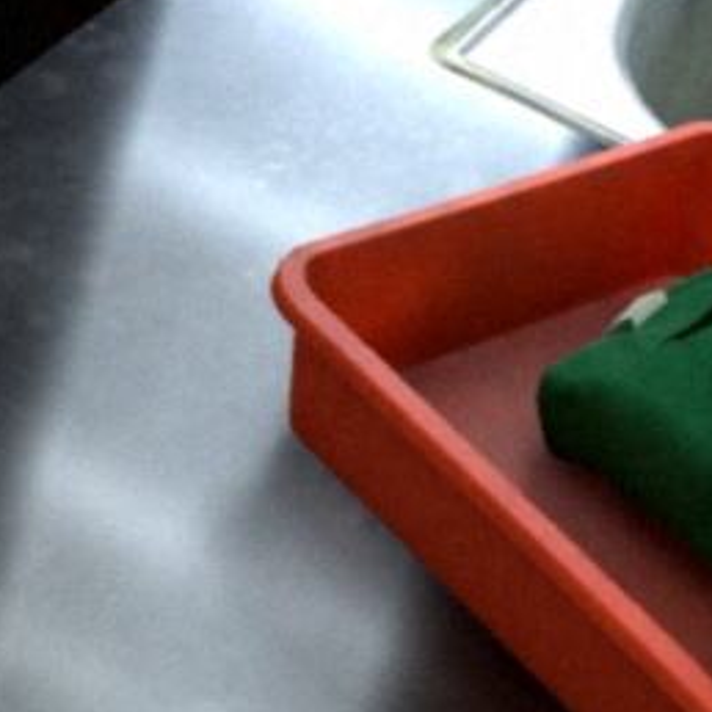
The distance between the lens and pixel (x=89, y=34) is 109.7 cm.
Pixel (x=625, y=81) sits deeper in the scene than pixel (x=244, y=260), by 16.6 cm.
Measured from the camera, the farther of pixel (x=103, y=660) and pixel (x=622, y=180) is pixel (x=622, y=180).
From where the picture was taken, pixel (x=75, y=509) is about 89.1 cm away.
